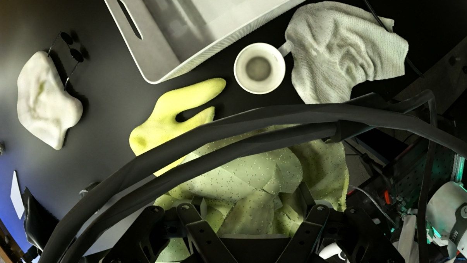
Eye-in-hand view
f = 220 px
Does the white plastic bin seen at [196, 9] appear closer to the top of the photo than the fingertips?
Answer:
Yes.
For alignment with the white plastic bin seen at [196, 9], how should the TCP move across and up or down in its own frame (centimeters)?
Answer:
You'd move 11.3 centimeters to the left and 24.3 centimeters up.
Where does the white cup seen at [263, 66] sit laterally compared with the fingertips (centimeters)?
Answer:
Maybe 2.9 centimeters to the right.
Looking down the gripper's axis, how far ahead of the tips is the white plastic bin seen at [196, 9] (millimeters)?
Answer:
Approx. 287 millimeters.
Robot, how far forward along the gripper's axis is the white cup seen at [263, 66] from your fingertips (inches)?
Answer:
Roughly 11.3 inches ahead of the tips.
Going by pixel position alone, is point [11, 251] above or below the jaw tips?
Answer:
In the picture, point [11, 251] is below the jaw tips.
